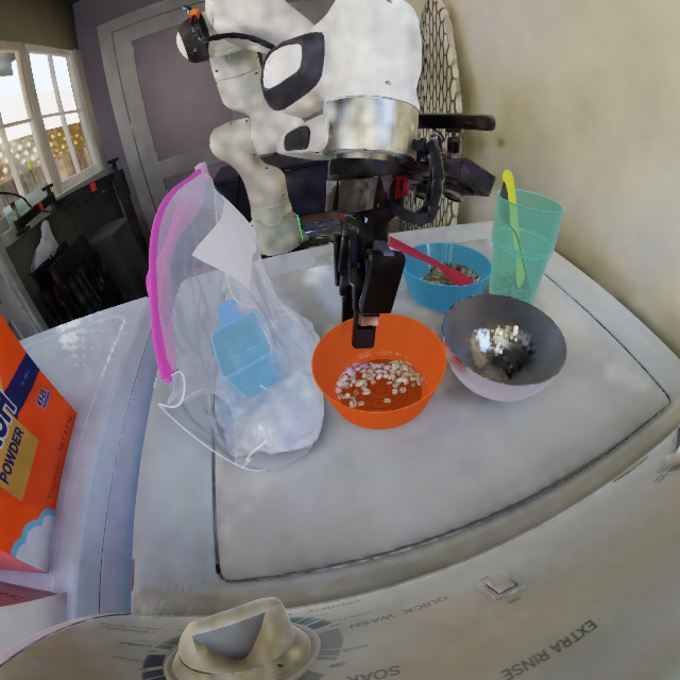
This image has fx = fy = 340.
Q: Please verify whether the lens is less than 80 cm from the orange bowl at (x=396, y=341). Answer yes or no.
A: yes
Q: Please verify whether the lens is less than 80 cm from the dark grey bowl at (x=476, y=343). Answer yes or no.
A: yes
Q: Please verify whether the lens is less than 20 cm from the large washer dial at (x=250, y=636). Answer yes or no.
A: yes
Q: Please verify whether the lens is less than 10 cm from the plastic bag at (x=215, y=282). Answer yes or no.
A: no
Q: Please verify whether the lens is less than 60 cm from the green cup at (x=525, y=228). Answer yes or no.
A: yes
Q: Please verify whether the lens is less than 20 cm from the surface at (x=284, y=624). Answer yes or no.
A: yes
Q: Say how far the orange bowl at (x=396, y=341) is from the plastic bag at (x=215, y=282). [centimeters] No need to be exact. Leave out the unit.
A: 21
